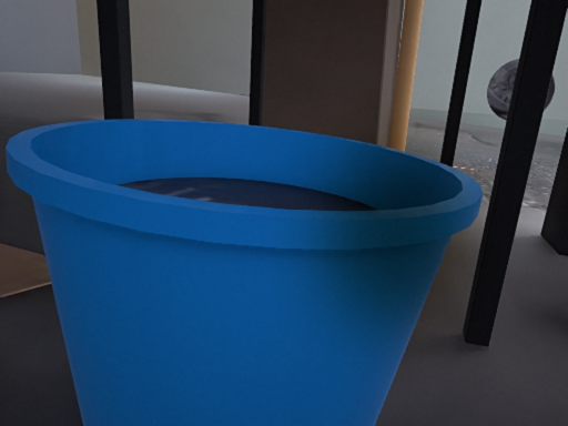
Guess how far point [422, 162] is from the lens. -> 39.1 cm
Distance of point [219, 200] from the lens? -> 40.3 cm
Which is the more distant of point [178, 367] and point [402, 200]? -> Point [402, 200]
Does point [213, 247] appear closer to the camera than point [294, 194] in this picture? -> Yep
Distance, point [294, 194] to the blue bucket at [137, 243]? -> 25.1 cm
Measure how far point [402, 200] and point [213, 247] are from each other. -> 24.5 cm
